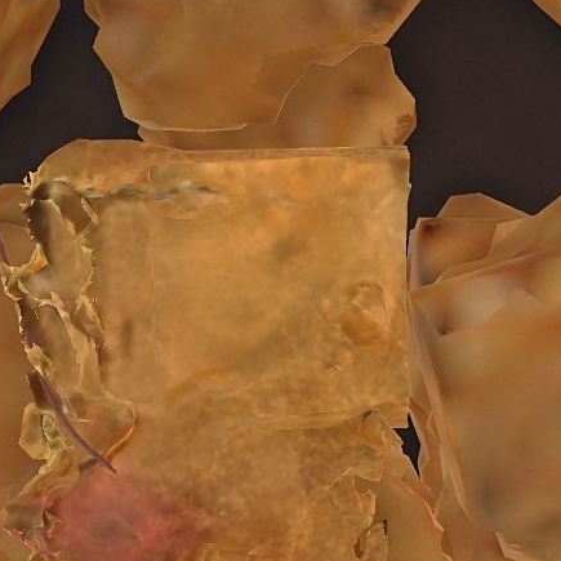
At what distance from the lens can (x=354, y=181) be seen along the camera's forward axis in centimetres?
15.1

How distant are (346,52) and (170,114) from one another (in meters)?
0.05

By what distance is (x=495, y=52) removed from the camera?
26.8cm

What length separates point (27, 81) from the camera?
0.26 metres

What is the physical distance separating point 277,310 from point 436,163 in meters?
0.14

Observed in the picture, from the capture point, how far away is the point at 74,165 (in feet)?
0.51

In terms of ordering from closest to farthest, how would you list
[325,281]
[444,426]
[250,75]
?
1. [325,281]
2. [444,426]
3. [250,75]

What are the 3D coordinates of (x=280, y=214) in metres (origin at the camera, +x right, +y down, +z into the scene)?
(0.000, -0.011, 0.150)

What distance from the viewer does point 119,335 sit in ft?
0.49

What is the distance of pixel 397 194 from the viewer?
0.15 metres

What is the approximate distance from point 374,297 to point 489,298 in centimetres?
3.0

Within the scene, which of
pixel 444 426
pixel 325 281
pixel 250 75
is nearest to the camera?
pixel 325 281

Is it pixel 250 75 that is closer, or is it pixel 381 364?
pixel 381 364

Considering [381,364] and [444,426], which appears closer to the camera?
[381,364]

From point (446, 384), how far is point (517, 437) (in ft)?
0.06

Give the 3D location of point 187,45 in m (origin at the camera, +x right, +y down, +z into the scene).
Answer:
(-0.021, -0.053, 0.206)

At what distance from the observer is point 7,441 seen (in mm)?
184

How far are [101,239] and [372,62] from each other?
123 millimetres

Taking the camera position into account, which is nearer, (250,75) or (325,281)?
(325,281)

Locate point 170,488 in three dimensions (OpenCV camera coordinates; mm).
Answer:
(-19, 35, 149)

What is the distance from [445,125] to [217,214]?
14.0 cm

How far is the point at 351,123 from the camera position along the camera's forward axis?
24.2 cm

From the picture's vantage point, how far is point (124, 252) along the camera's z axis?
0.15 meters
